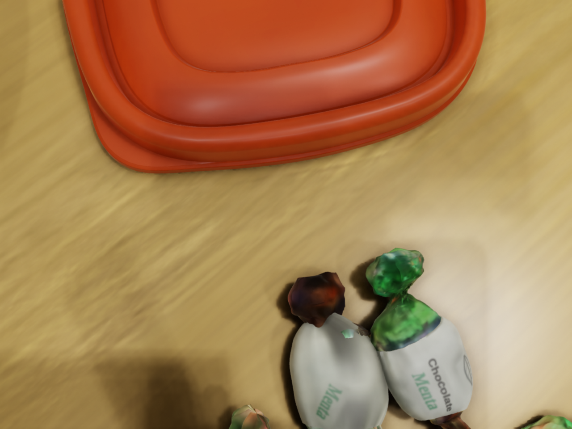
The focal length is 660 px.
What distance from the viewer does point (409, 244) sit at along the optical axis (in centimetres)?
17.1

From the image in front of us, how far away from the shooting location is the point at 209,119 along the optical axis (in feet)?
0.558

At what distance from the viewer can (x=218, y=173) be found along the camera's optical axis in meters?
0.173

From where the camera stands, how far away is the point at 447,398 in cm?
14.9

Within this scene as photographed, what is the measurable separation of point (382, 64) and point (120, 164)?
74 mm

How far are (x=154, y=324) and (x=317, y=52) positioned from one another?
0.272 ft

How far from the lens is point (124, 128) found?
16.3 centimetres

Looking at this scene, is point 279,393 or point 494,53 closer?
point 279,393

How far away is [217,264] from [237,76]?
4.9cm

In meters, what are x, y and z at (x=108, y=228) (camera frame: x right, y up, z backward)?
(-0.046, -0.004, -0.169)

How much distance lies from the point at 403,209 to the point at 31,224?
9.6cm

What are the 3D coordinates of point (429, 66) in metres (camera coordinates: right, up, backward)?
(0.039, 0.040, -0.177)

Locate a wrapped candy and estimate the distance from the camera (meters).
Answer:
[426, 390], 0.148 meters

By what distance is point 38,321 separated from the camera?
0.534 feet

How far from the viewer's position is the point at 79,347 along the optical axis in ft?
0.531

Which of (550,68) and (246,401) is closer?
(246,401)

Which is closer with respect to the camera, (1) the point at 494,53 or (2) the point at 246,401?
(2) the point at 246,401

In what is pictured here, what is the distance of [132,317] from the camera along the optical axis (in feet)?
0.538
